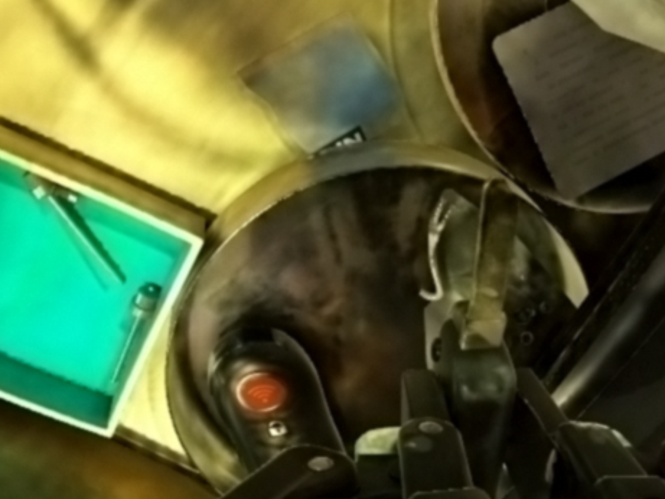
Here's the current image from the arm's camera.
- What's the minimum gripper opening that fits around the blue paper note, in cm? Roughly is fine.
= 3
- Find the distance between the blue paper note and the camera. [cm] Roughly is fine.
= 18
